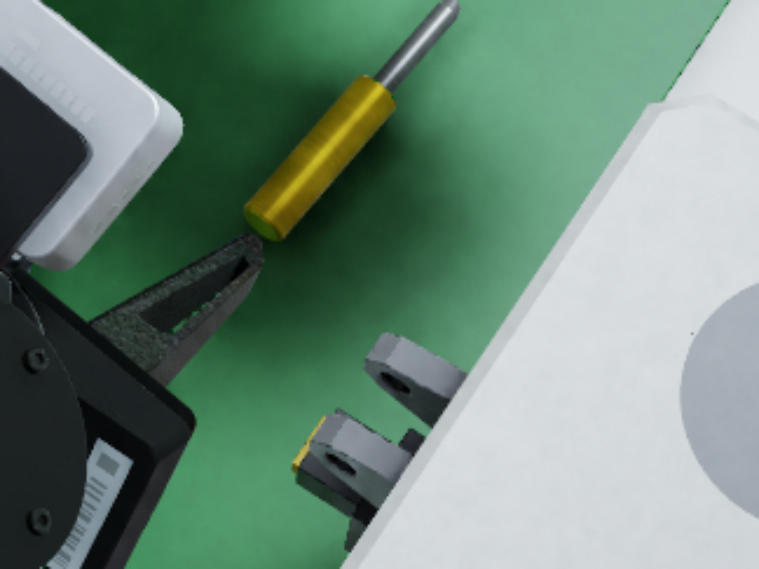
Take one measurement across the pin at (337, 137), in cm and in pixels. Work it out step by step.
Real span ≈ 7.6 cm
Endpoints: (257, 229), (456, 1)
Span in pixels = √((456 − 257)² + (229 − 1)²) = 303 px
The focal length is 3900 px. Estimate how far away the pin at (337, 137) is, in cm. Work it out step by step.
Distance from the camera = focal length × real span ÷ span in pixels = 3900 × 7.6 ÷ 303 = 97.8 cm
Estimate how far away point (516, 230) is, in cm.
93.3
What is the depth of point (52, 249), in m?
0.74
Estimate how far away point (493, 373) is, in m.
0.71
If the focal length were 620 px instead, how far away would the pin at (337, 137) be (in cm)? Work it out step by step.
Distance from the camera = focal length × real span ÷ span in pixels = 620 × 7.6 ÷ 303 = 15.6 cm
